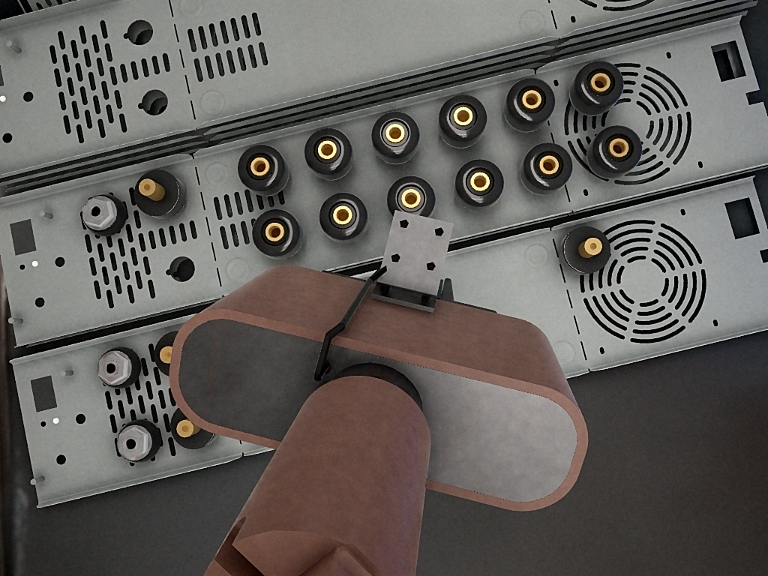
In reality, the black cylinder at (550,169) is 34 mm wide.
